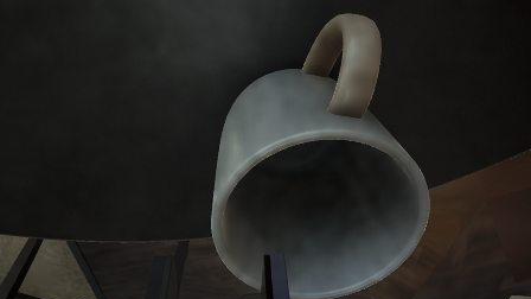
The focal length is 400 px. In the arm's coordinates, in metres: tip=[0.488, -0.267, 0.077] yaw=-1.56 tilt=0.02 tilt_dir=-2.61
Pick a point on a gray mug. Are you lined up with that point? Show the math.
Gray mug: at (360, 199)
Where the gripper would land: (218, 231)
Error right in the image ≈ 0.077 m
Error up in the image ≈ -0.018 m, after correcting for the viewing angle (in raw pixels, the point is above the landing spot)
Image right, in the arm's axes = (cos(yaw), sin(yaw)) = (cos(-1.56), sin(-1.56)) = (0.011, -1.000)
Image up, in the arm's axes = (-sin(yaw), cos(yaw)) = (1.000, 0.011)
Move = error right * image right + error up * image up = 0.077 * (0.011, -1.000) + (-0.018) * (1.000, 0.011) = (-0.017, -0.077) m
Target = tip + move = (0.488, -0.267) + (-0.017, -0.077) = (0.471, -0.344) m
Distance to move = sqrt((-0.017)^2 + (-0.077)^2) = 0.079 m
Lined up (within 0.02 m)? 0.079 >= 0.02, so no
